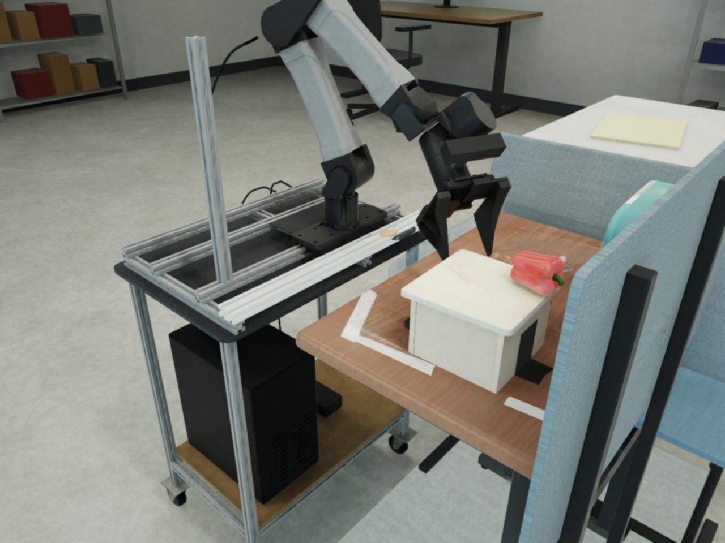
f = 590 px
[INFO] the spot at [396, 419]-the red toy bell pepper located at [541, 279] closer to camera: the red toy bell pepper located at [541, 279]
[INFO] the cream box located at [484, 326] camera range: 69.4 cm
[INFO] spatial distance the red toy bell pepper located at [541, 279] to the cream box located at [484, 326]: 10.1 cm
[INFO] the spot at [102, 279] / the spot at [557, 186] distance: 182.9 cm
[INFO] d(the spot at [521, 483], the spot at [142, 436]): 121.8 cm
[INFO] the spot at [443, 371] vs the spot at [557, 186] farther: the spot at [557, 186]
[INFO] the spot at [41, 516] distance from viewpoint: 136.3 cm
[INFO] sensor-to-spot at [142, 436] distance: 158.5 cm
